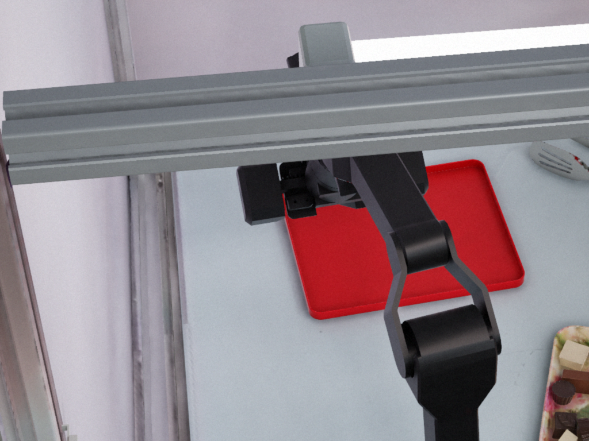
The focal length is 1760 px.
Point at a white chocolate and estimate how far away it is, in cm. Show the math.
Pixel: (573, 354)
Edge pixels: (561, 351), (586, 359)
Apparent size = √((586 − 561)² + (359 − 351)²) = 26 px
Actual size ≈ 2.8 cm
Depth = focal length × actual size ÷ apparent size = 1760 × 2.8 ÷ 26 = 189.5 cm
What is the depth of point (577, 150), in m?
2.135
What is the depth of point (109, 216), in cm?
181.0
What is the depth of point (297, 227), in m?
2.058
